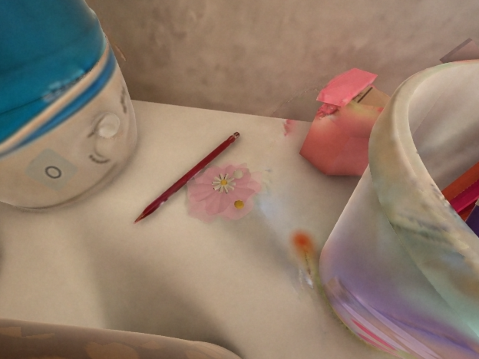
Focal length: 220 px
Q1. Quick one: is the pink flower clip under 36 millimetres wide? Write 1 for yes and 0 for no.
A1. 0

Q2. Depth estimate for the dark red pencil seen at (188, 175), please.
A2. Approx. 235 millimetres

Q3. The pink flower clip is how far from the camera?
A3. Approx. 217 millimetres

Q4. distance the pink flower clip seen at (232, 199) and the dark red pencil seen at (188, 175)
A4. Approx. 56 millimetres

